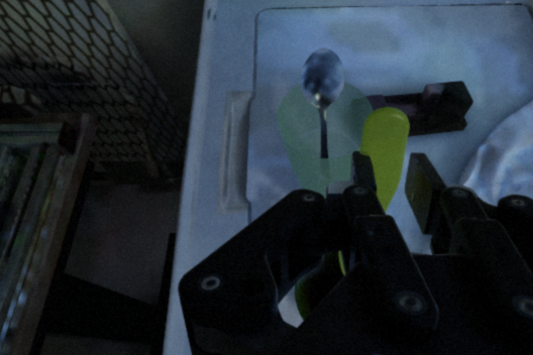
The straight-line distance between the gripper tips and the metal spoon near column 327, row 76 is 15.0cm.
